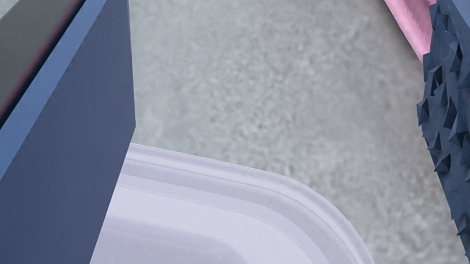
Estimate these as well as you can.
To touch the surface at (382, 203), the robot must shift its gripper 2.3 cm right, 5.6 cm down and 5.6 cm forward.
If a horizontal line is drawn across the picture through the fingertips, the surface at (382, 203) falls below it.
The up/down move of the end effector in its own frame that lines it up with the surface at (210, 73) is 3.3 cm down.
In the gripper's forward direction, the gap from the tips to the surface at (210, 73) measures 7.1 cm.
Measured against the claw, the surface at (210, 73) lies left.
